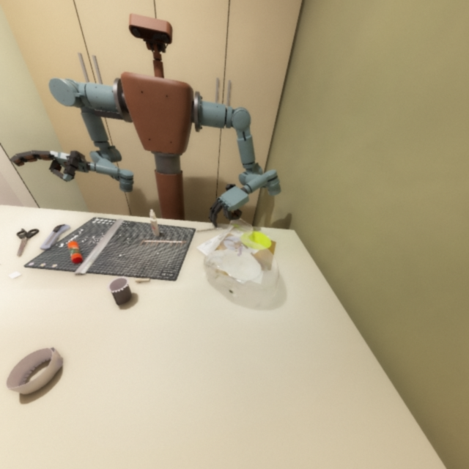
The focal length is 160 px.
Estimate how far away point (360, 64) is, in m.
0.53
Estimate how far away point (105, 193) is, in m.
1.51
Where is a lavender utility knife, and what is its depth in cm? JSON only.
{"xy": [64, 227], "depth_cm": 63.9}
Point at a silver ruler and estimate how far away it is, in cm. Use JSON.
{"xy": [85, 264], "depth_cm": 51.7}
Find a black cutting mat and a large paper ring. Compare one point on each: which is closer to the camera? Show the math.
Black cutting mat: at (146, 256), depth ≈ 58.3 cm
Large paper ring: at (38, 356), depth ≈ 31.7 cm
Comparison: 31.7 < 58.3
Closer to the camera: large paper ring
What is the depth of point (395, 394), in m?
0.36
